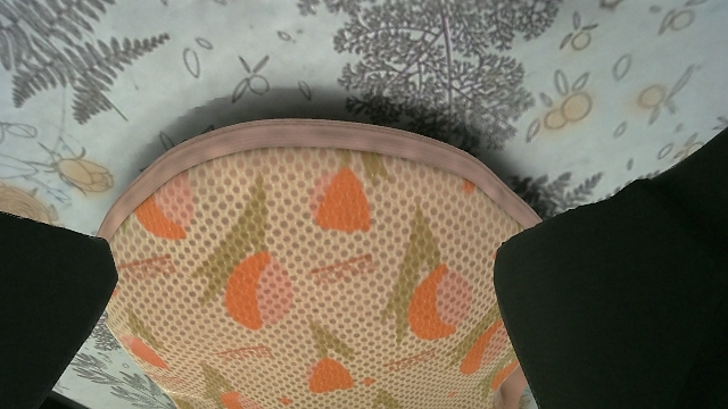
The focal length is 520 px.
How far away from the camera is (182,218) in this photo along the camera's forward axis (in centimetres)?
16.7

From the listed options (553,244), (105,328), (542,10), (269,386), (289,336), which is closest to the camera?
(553,244)

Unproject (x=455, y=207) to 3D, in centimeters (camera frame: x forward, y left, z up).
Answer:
(17.3, -3.0, -0.1)

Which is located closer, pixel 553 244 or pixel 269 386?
pixel 553 244

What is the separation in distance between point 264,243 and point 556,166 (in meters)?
0.110

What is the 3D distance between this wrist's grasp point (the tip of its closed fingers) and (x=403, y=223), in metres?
0.059

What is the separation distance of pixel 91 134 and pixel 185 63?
0.158ft

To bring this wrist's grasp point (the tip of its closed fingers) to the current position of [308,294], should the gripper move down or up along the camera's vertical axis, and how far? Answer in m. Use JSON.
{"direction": "down", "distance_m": 0.026}

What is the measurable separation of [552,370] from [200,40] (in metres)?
0.131

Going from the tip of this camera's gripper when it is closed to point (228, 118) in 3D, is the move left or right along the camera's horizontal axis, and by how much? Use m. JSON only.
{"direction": "left", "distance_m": 0.033}

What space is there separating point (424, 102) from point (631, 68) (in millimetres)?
66

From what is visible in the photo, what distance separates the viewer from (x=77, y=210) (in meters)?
0.208

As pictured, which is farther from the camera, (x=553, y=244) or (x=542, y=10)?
(x=542, y=10)

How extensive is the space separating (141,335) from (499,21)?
0.170 meters

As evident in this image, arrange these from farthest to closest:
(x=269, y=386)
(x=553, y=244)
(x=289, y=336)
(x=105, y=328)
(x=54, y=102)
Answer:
(x=105, y=328)
(x=269, y=386)
(x=289, y=336)
(x=54, y=102)
(x=553, y=244)

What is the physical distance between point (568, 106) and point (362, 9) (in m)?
0.077

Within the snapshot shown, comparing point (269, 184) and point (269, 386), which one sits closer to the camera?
point (269, 184)

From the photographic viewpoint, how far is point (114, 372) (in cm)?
30.4

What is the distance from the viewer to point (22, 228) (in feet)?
0.287

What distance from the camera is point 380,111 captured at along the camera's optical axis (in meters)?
0.176

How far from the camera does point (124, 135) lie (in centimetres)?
18.2

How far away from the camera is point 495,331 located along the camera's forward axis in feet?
0.719

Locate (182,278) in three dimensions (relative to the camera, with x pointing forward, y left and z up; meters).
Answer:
(0.180, 0.062, -0.026)

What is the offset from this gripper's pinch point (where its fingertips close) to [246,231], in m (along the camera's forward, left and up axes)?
(0.051, 0.025, -0.003)

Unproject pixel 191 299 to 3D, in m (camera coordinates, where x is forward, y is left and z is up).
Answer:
(0.184, 0.061, -0.033)

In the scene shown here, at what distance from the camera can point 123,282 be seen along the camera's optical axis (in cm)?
18.5

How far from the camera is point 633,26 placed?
155 mm
